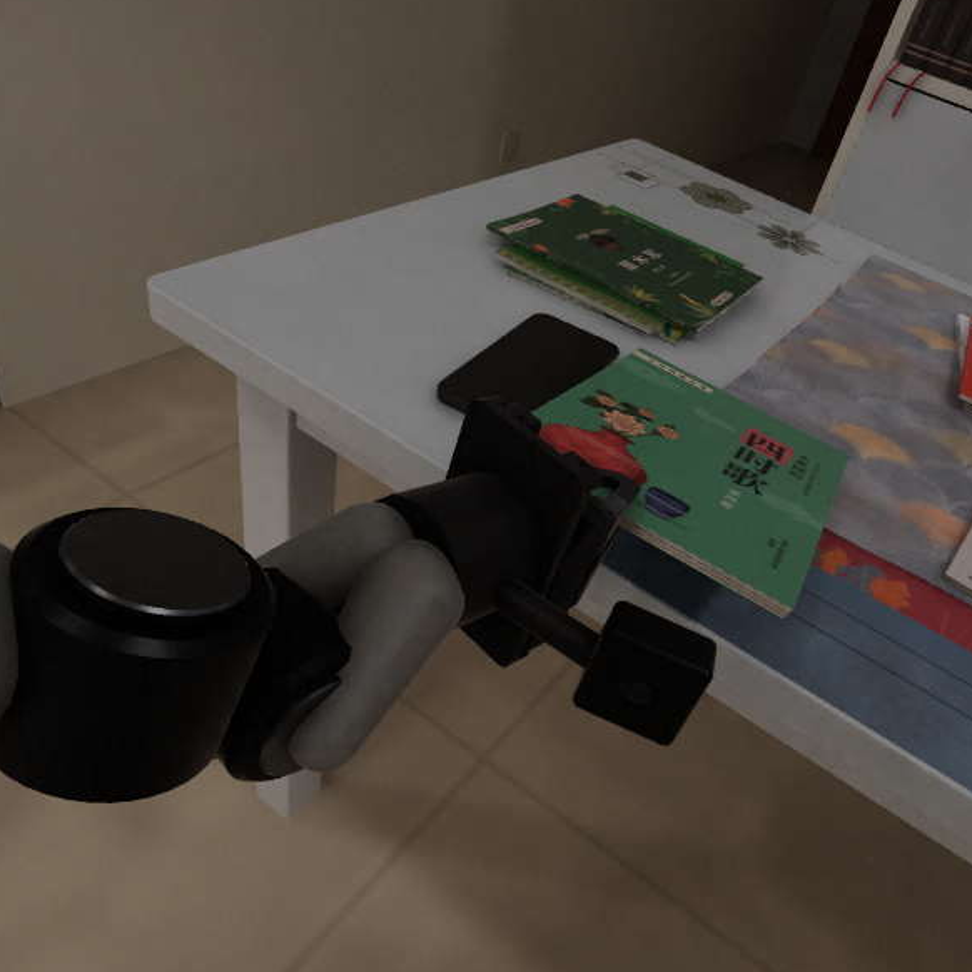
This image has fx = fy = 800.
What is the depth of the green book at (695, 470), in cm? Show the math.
Actual span ≈ 16.7 cm
Edges: (561, 395), (819, 539)
Apparent span = √((819 − 561)² + (539 − 395)²) = 295 px
Depth = focal length × actual span / apparent span = 800 × 16.7 / 295 = 45.3 cm
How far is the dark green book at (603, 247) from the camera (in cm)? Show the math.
Actual span ≈ 23.1 cm
Edges: (524, 212), (733, 306)
Apparent span = √((733 − 524)² + (306 − 212)²) = 229 px
Depth = focal length × actual span / apparent span = 800 × 23.1 / 229 = 80.7 cm
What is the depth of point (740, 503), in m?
0.44
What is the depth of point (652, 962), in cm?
103.6
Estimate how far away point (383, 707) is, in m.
0.27
